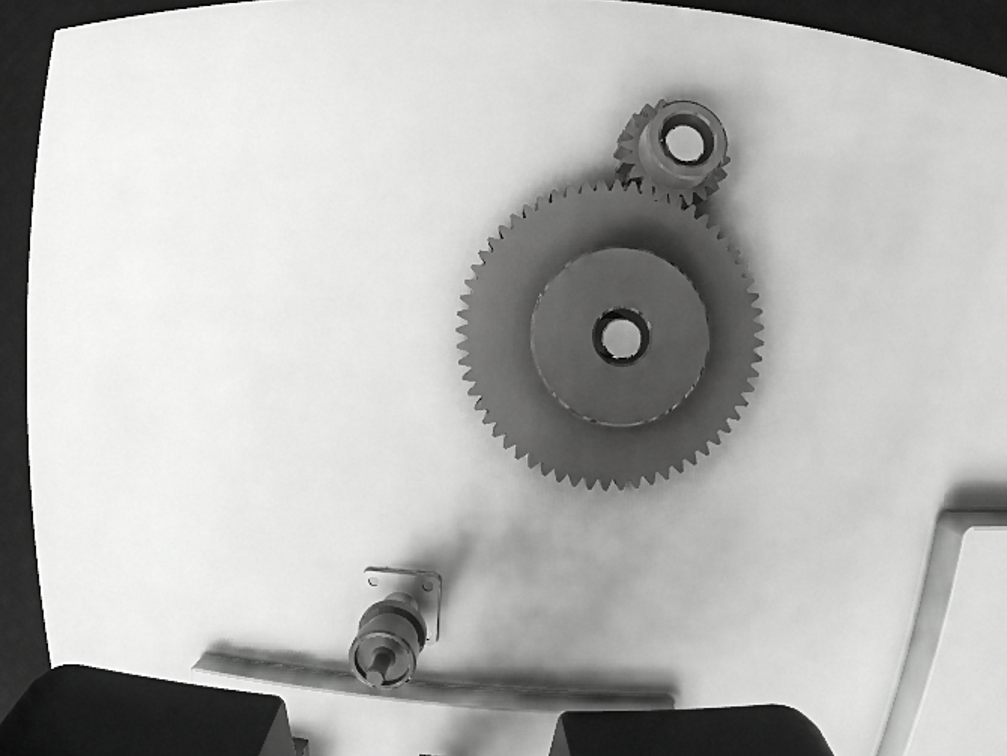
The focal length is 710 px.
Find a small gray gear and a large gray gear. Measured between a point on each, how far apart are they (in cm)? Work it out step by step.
Small gray gear: at (642, 136), depth ≈ 12.8 cm
Large gray gear: at (648, 257), depth ≈ 12.5 cm
Gap across the image ≈ 2.5 cm
Depth gap = 12.8 − 12.5 = 0.3 cm
Straight-line distance = √(gap across the image² + depth gap²) = √(2.5² + 0.3²) = 2.5 cm
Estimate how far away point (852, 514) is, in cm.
14.7
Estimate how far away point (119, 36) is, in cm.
15.0
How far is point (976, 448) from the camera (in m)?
0.142
